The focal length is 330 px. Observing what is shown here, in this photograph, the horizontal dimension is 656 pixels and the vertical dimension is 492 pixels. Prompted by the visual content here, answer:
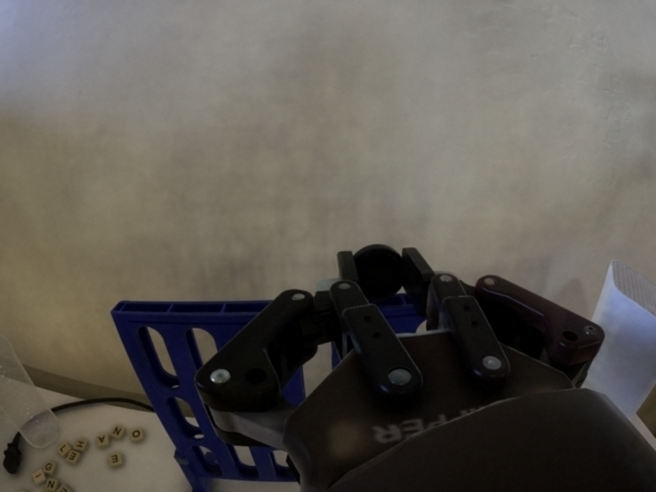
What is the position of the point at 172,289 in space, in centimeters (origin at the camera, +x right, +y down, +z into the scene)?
(-18.9, 5.3, 36.3)

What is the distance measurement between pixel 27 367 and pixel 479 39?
37.02 inches

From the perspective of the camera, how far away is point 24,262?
0.352 meters

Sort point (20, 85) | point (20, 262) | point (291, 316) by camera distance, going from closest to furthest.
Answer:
point (291, 316)
point (20, 85)
point (20, 262)

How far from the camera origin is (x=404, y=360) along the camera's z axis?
0.078 metres

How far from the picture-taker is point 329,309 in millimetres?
123

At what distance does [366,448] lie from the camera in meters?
0.061

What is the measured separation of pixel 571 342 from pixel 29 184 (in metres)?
0.547

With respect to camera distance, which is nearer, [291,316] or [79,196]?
[291,316]

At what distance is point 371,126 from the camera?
0.294 m

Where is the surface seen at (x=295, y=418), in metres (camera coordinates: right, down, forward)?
(-0.008, 0.041, 0.070)

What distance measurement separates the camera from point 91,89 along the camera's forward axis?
26.8 cm

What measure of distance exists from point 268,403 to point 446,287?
0.262 ft

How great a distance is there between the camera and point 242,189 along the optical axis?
0.318 meters

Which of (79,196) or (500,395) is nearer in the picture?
(500,395)

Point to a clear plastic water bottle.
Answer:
(13, 376)

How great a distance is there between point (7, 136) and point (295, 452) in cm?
52.8

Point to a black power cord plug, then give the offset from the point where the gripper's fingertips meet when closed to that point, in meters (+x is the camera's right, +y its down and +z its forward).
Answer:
[15, 439], offset (-0.462, 0.258, 0.070)

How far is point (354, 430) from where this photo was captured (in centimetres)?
6.6
